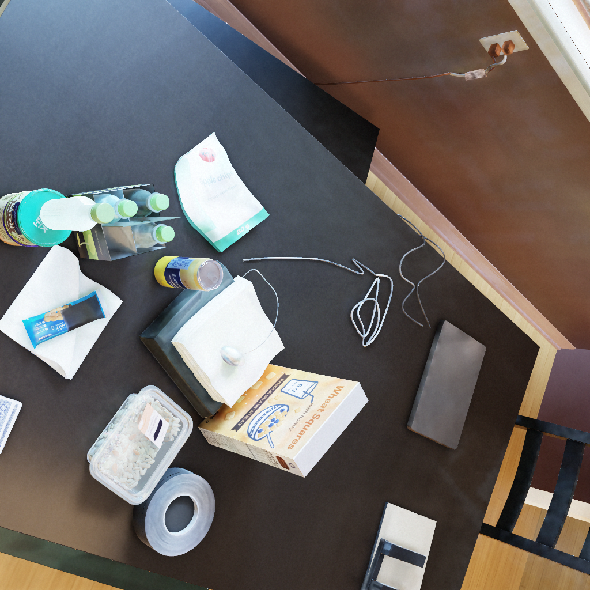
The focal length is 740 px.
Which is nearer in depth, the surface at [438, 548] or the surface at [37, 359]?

the surface at [37, 359]

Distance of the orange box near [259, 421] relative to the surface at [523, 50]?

1.22 metres

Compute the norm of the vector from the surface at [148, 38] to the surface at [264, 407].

0.71 metres

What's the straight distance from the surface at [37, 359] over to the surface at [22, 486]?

0.21 metres

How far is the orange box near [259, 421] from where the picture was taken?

1.38 metres

